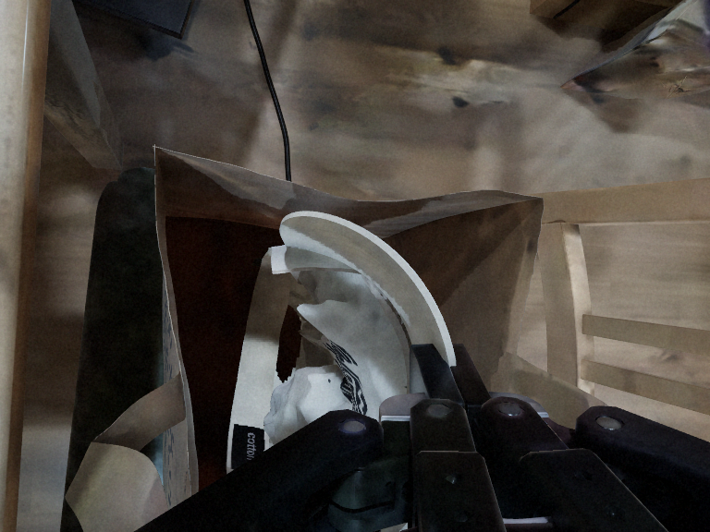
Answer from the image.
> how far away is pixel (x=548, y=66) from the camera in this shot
about 117.7cm
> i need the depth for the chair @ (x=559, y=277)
about 59.0cm
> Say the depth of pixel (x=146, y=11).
about 93.1cm
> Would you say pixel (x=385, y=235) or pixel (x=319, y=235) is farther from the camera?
pixel (x=385, y=235)
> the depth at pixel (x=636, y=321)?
about 51.2cm
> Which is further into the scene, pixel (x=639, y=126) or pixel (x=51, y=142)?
pixel (x=639, y=126)
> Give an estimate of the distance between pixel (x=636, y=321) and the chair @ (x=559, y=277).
about 9.5cm
